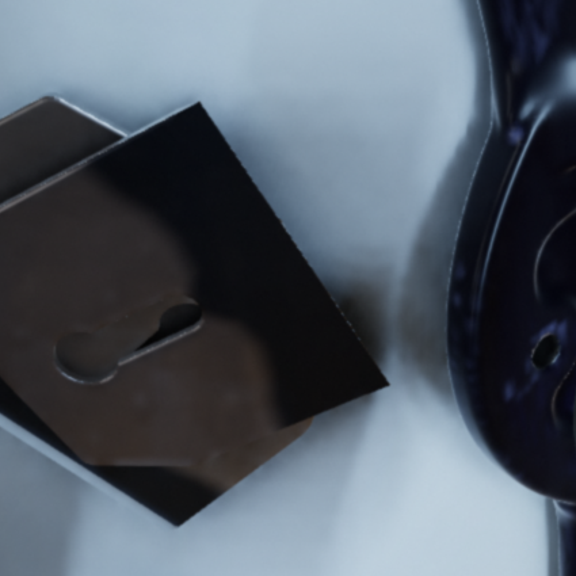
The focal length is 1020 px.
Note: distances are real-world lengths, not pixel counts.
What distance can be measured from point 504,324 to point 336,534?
0.055 metres

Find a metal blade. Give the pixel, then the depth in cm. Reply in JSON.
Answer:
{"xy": [258, 374], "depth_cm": 13.0}

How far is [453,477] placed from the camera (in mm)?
145

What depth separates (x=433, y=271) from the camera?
0.126m

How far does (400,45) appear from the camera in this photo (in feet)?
0.360

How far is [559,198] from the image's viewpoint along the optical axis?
0.110 metres

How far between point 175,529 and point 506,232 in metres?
0.075

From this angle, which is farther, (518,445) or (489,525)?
(489,525)

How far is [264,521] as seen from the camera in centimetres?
15.2

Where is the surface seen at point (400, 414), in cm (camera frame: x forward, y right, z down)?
(13.9, 1.5, 1.7)

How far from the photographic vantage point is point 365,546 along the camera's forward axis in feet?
0.507

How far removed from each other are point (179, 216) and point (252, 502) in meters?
0.052

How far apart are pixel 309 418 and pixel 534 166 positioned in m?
0.048

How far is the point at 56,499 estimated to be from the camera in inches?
5.96

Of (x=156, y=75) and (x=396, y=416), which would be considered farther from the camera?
(x=396, y=416)

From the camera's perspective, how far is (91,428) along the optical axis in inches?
5.37

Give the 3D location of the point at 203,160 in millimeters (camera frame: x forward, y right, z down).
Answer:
(113, -9, -14)
